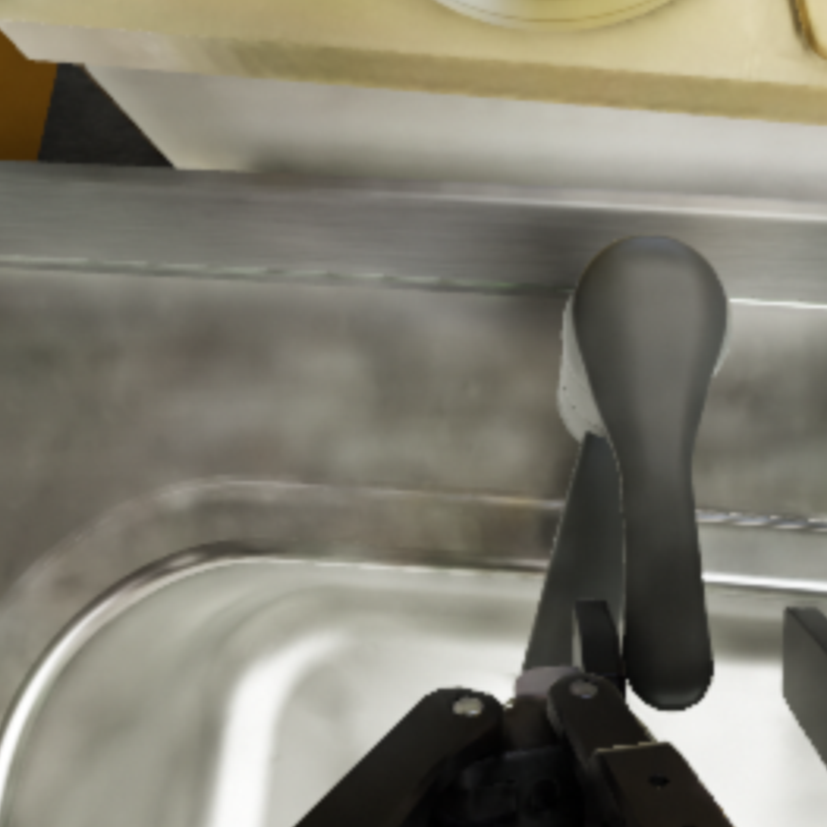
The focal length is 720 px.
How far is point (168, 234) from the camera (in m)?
0.266
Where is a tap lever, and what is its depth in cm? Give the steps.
Pixel: (636, 360)
Edges: (649, 232), (649, 707)
Size in pixels = 707 - 232 = 475 px
Real size ≈ 11.0 cm
Distance = focal length · real size / size in pixels = 720 · 11.0 / 475 = 16.7 cm
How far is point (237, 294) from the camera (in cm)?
29.2
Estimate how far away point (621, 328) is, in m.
0.173
